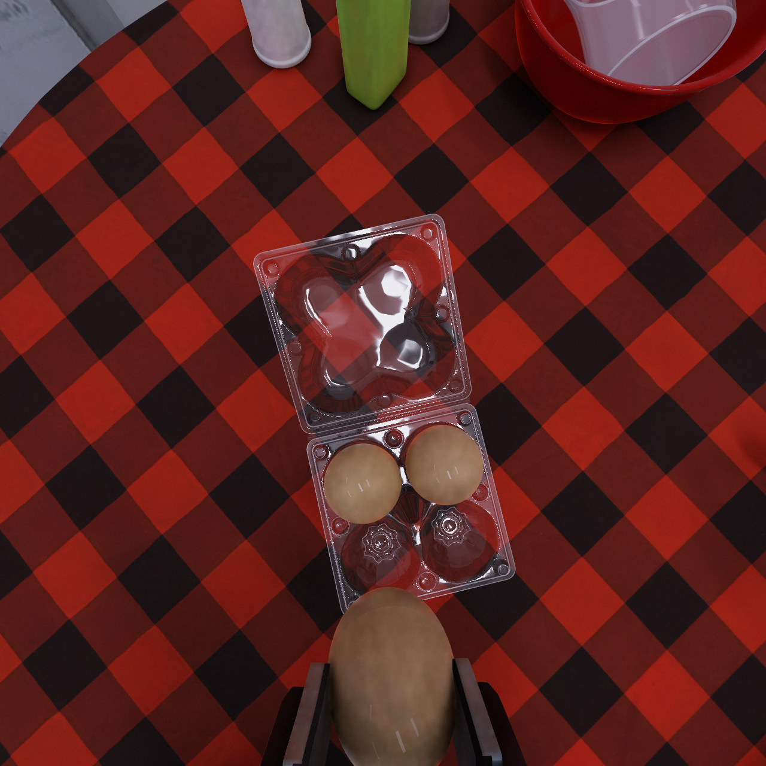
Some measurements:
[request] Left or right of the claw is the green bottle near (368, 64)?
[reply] Left.
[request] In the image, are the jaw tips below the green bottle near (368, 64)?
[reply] Yes.
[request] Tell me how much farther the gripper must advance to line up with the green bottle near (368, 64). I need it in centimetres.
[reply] 8.1 centimetres.
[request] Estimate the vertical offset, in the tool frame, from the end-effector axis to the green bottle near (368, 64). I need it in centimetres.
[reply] Up: 31.1 centimetres.
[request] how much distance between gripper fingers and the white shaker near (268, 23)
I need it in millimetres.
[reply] 365 millimetres.
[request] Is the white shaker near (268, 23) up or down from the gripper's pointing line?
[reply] Up.
